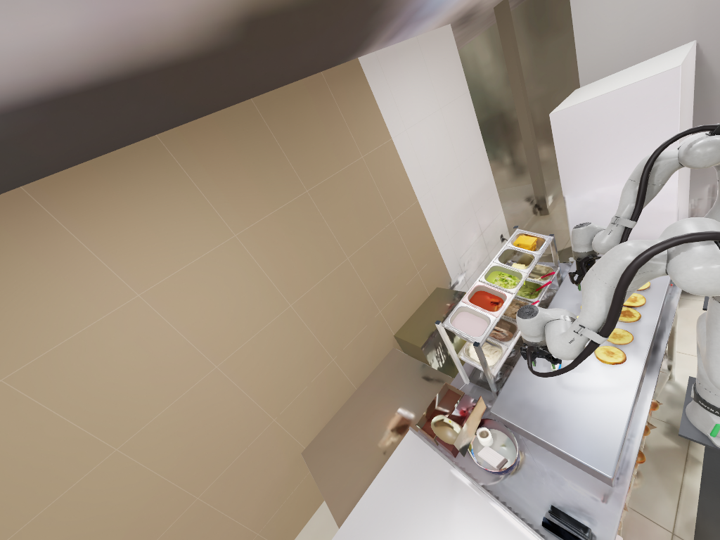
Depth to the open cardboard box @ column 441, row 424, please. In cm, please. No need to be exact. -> 116
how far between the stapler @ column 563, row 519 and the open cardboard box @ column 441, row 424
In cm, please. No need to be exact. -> 46
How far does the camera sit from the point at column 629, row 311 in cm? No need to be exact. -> 117
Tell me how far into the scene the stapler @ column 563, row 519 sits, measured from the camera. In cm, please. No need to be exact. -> 80
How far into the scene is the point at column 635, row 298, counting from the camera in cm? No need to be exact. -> 121
